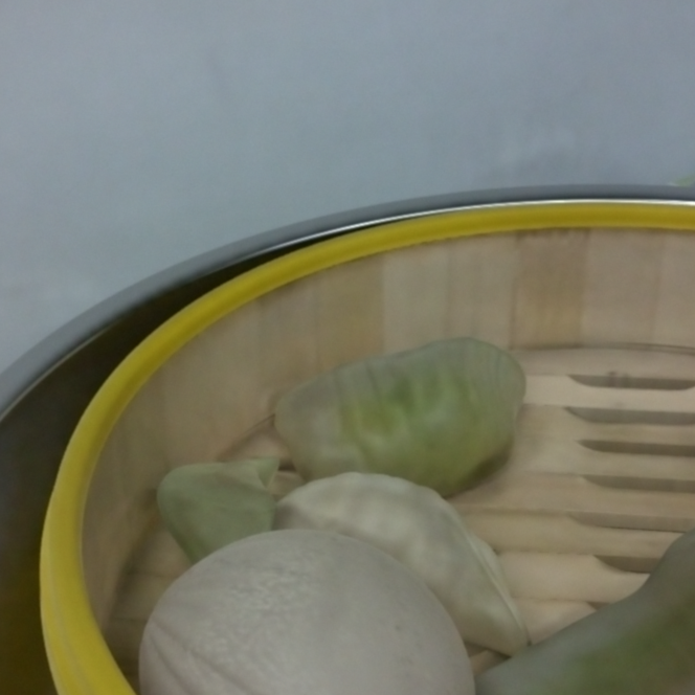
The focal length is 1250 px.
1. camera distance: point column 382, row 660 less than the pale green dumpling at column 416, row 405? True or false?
true
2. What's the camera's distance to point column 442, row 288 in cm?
around 30.3 cm
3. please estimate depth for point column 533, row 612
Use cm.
around 23.3 cm
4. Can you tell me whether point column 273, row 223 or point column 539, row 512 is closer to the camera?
point column 539, row 512
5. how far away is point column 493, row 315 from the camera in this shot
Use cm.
around 31.0 cm
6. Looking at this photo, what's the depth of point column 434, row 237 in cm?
around 29.2 cm
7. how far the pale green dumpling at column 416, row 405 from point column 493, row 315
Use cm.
around 6.2 cm
